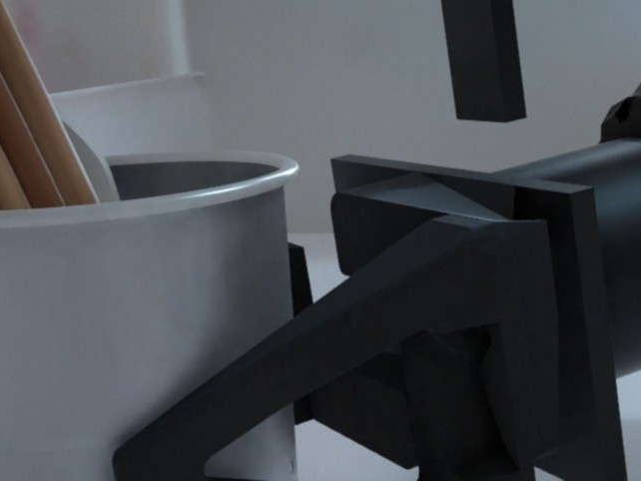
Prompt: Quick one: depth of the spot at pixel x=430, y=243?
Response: ~238 mm.

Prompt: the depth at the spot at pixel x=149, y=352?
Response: ~228 mm.

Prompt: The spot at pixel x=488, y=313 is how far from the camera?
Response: ~233 mm.

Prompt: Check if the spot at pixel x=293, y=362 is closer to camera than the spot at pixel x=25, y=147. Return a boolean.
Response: True

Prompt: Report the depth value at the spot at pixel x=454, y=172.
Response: ~292 mm.

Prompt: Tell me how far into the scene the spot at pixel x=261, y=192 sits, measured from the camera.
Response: ~238 mm.

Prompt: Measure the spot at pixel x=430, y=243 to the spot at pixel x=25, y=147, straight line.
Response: ~88 mm.

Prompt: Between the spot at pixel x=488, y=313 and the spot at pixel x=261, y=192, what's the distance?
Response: ~47 mm.

